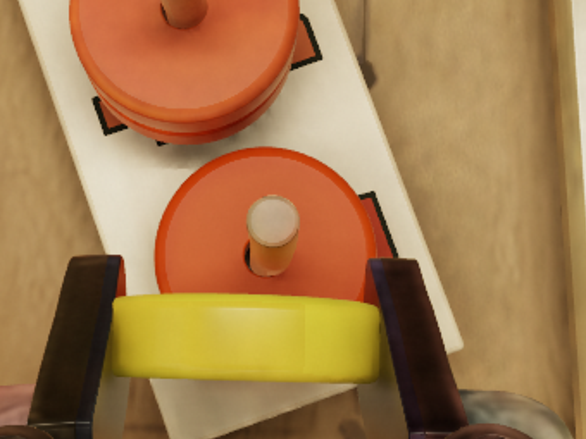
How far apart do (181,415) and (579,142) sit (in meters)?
0.08

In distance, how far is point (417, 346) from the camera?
126mm

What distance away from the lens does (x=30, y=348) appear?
19.6 cm

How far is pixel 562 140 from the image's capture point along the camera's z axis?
200mm

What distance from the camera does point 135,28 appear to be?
170 millimetres

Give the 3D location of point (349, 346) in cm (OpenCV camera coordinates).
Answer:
(0.7, 1.5, 12.7)

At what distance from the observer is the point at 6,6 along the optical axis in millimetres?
204

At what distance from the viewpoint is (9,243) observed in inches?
7.80

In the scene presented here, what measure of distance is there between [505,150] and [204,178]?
6.1 centimetres

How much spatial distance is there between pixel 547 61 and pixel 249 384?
0.08 m

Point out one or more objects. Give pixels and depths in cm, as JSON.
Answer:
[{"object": "yellow token", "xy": [147, 350], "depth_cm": 12.5}, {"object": "orange token", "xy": [157, 78], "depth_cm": 16.9}]

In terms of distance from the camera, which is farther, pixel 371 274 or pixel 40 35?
pixel 40 35

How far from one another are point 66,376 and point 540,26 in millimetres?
126

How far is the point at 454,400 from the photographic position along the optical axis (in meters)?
0.12

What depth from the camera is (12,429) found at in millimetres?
107

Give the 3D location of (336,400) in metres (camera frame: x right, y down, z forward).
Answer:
(0.008, 0.033, 0.197)
